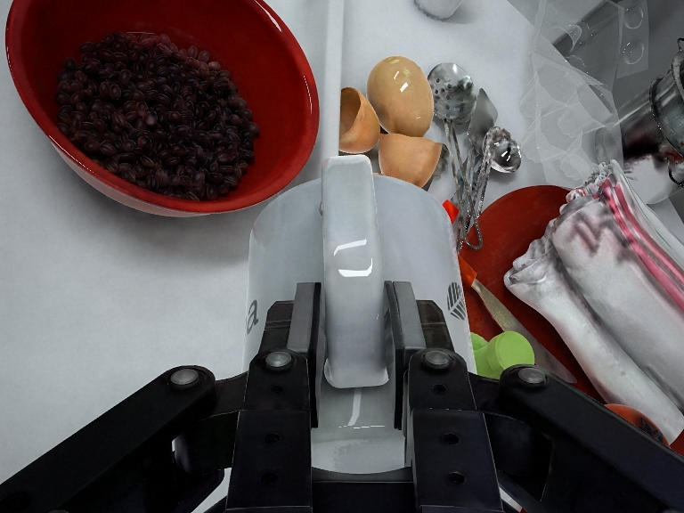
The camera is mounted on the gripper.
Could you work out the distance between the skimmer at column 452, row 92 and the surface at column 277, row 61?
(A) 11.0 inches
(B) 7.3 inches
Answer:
B
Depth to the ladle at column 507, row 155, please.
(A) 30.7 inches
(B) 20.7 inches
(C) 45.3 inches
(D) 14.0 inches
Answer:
B
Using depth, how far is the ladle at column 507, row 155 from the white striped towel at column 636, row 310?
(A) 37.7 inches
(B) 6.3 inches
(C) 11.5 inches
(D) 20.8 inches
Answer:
B
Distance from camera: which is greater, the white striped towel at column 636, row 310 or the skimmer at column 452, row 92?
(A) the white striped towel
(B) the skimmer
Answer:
B
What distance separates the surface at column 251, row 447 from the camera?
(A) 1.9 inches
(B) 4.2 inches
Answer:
B
